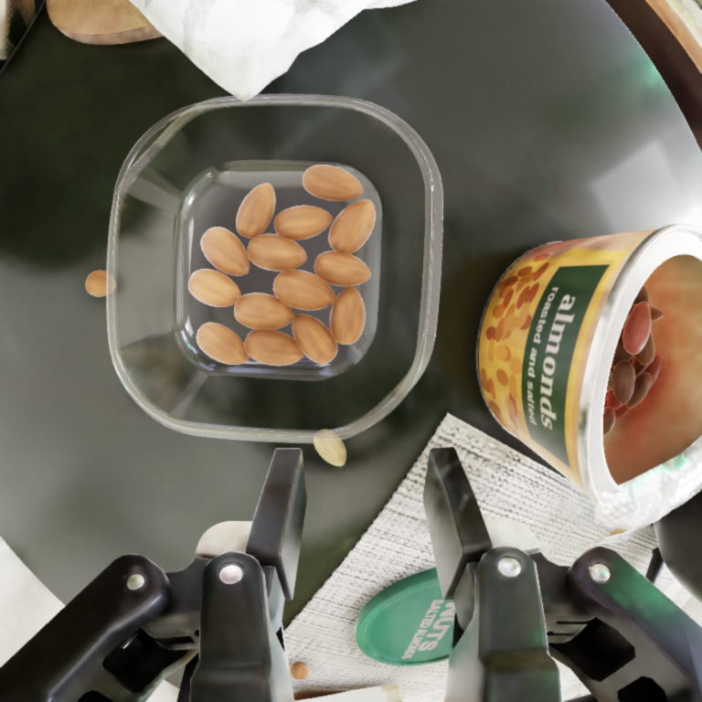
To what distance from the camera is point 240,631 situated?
0.136 feet

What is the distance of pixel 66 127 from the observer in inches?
3.74

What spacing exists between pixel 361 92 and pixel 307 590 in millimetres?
210

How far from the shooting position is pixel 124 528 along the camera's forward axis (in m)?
0.13

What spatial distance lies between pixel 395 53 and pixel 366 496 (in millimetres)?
174

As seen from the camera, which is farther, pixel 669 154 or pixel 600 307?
pixel 669 154

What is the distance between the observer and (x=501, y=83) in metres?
0.11

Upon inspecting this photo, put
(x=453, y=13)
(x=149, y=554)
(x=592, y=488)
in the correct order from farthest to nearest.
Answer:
(x=149, y=554)
(x=453, y=13)
(x=592, y=488)

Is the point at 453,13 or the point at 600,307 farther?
the point at 453,13

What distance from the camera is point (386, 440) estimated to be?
0.13m

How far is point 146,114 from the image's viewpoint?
99 millimetres

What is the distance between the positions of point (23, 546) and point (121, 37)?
0.906 ft

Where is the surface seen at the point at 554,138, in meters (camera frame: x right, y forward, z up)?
(0.084, 0.112, 0.088)

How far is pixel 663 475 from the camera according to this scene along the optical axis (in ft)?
0.24

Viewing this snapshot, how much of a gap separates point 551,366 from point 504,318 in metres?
0.03

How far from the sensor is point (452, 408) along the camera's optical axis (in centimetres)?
12.8

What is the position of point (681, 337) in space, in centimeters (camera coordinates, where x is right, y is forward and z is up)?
(13.1, 9.8, 0.5)

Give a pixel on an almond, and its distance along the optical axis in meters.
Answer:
(250, 222), 0.102 meters
